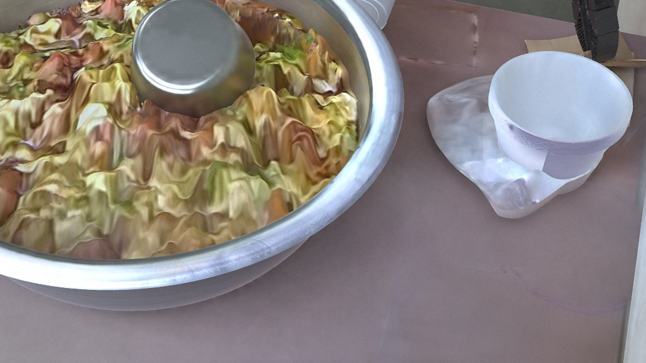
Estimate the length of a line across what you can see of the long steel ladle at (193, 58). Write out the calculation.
Physical span ≈ 13.3 cm
Edges: (131, 58), (255, 58)
Span in pixels = 255 - 131 = 124 px
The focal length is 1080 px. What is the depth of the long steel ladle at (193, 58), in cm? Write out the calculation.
Depth = focal length * physical span / span in pixels = 1080 * 13.3 / 124 = 115.8 cm
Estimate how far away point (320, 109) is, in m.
1.142
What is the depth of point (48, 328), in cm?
105.2
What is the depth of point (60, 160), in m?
1.070
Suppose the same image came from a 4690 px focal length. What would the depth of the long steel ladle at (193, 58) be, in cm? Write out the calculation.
Depth = focal length * physical span / span in pixels = 4690 * 13.3 / 124 = 503.0 cm
